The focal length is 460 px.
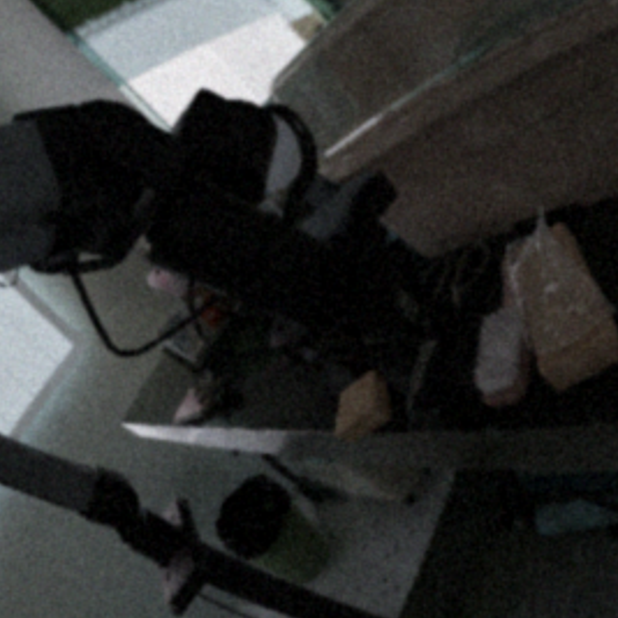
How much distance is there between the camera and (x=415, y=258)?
0.513 metres

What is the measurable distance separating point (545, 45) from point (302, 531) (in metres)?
1.331

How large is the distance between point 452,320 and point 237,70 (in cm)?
65.2

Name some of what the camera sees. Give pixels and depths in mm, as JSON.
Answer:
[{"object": "light blue tube", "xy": [561, 521], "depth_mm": 416}, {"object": "dark drawer", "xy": [454, 609], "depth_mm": 469}, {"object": "green bin", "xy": [283, 533], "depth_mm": 1214}, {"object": "rectangular container", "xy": [607, 105], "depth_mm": 253}]

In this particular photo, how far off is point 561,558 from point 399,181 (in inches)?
17.82

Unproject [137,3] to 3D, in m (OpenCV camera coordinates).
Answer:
(-0.356, -0.608, 0.737)

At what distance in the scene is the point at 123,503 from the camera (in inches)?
20.02

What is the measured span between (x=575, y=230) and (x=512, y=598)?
1.373 feet

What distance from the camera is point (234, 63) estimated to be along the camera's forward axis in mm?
759

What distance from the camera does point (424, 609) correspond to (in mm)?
446

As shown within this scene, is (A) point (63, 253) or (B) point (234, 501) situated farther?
(B) point (234, 501)

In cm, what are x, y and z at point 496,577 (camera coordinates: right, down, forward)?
(22.4, 32.9, 46.0)

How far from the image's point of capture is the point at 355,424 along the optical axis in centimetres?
35.6

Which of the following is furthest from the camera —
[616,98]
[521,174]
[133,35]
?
[133,35]

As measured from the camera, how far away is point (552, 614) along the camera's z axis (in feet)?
1.220

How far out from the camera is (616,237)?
0.926ft

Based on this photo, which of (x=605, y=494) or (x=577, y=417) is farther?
(x=605, y=494)

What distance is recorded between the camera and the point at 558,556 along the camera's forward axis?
41.6 cm
